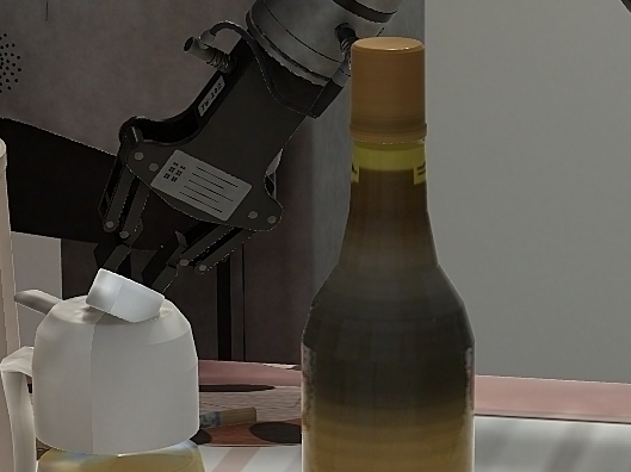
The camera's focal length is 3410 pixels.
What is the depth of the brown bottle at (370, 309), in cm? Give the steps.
Physical span ≈ 7.1 cm
Opposite edges: (310, 309), (466, 309)
Span in the image = 466 - 310 = 156 px
Depth = focal length * physical span / span in the image = 3410 * 7.1 / 156 = 155.2 cm
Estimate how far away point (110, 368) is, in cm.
132.1
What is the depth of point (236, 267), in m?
2.118
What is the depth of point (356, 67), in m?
1.517
